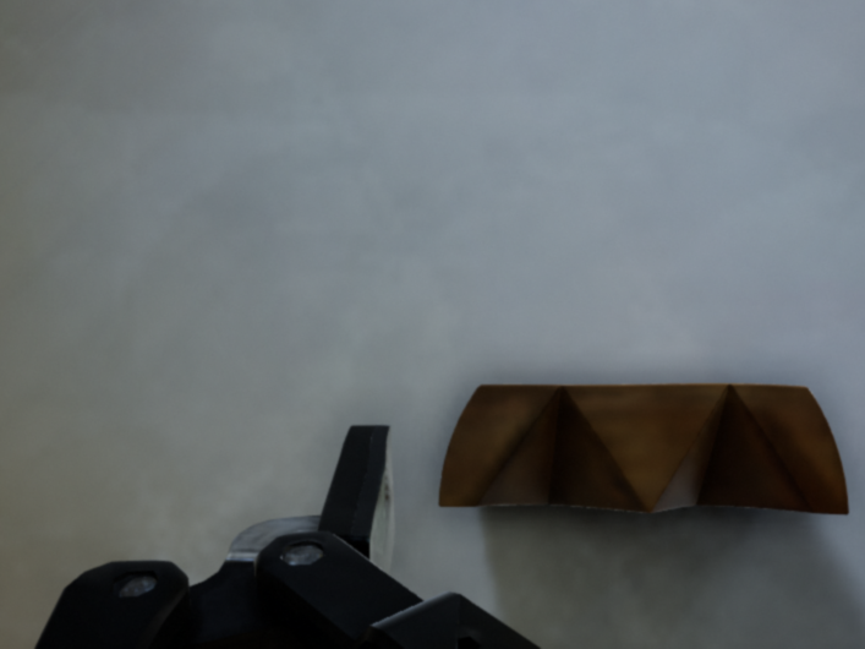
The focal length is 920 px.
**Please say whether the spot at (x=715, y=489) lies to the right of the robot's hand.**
Yes

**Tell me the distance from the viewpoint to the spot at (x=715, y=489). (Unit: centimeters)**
It's 17.8 centimetres away.

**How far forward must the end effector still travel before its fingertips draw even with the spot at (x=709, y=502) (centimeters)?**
0.8 centimetres ahead.

